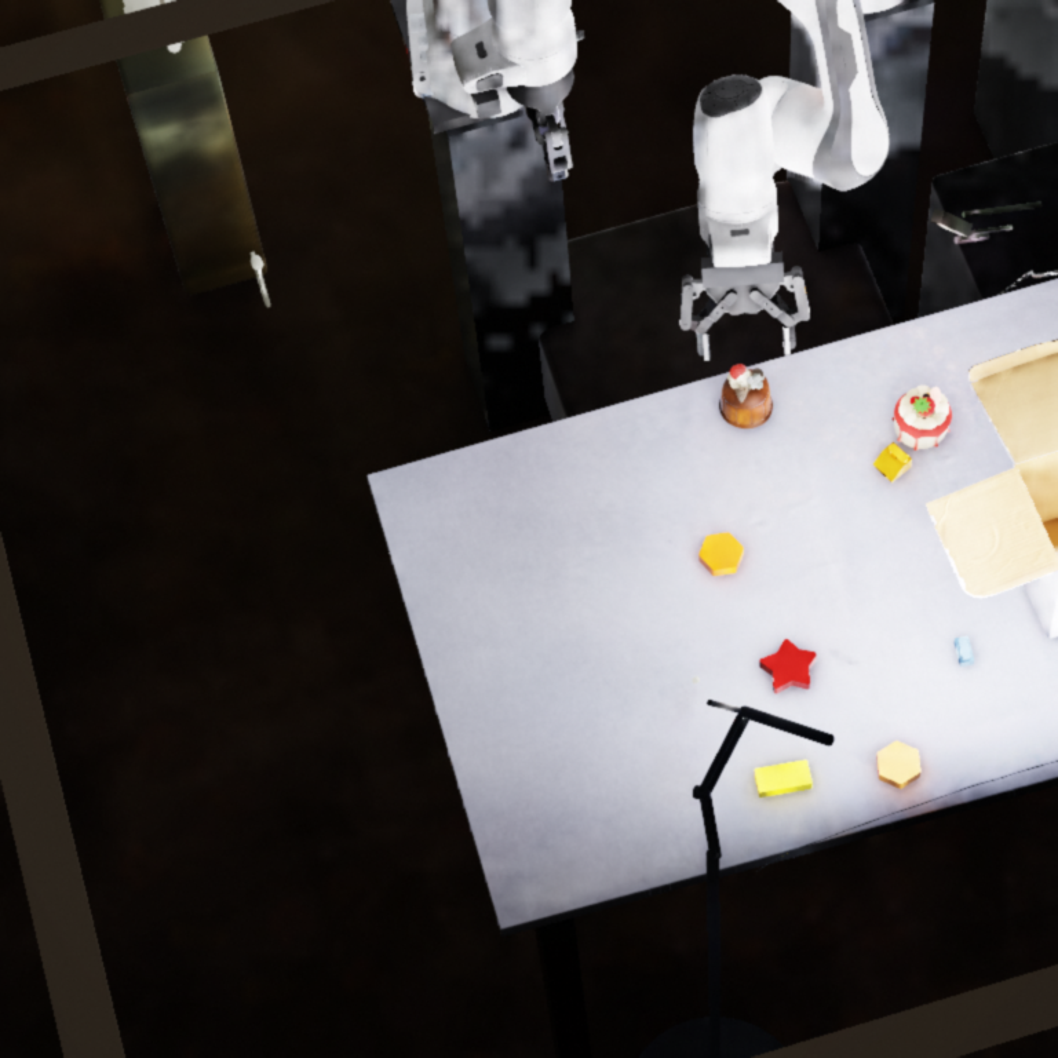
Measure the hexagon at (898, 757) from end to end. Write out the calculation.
Actual size ~ 5.3 cm
Opposite edges: (898, 741), (898, 787)
Apparent size = 787 - 741 = 46 px
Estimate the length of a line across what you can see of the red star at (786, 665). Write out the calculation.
Actual size ~ 6.1 cm
Opposite edges: (761, 669), (815, 662)
Apparent size = sqrt((815 - 761)**2 + (669 - 662)**2) = 54 px
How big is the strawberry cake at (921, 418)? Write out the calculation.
Actual size ~ 7.4 cm
Opposite edges: (917, 385), (926, 448)
Apparent size = sqrt((926 - 917)**2 + (448 - 385)**2) = 64 px
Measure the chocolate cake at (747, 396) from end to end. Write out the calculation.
Actual size ~ 5.7 cm
Opposite edges: (720, 396), (770, 396)
Apparent size = 770 - 720 = 50 px
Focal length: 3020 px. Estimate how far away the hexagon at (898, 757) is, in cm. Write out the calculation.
Distance = focal length * actual size / apparent size = 3020 * 5.3 / 46 = 348.0 cm
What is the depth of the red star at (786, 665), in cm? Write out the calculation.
Distance = focal length * actual size / apparent size = 3020 * 6.1 / 54 = 341.1 cm
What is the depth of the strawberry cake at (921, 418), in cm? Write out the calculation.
Distance = focal length * actual size / apparent size = 3020 * 7.4 / 64 = 349.2 cm
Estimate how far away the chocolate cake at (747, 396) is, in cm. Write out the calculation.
Distance = focal length * actual size / apparent size = 3020 * 5.7 / 50 = 344.3 cm
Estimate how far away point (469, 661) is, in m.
3.419
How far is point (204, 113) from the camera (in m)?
4.183
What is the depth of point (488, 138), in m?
3.788
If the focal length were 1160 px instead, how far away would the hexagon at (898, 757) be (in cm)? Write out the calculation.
Distance = focal length * actual size / apparent size = 1160 * 5.3 / 46 = 133.7 cm
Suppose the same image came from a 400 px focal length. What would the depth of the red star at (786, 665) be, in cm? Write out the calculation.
Distance = focal length * actual size / apparent size = 400 * 6.1 / 54 = 45.2 cm
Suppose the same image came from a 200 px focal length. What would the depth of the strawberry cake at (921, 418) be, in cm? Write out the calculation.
Distance = focal length * actual size / apparent size = 200 * 7.4 / 64 = 23.1 cm
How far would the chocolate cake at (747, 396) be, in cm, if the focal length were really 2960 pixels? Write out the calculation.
Distance = focal length * actual size / apparent size = 2960 * 5.7 / 50 = 337.4 cm
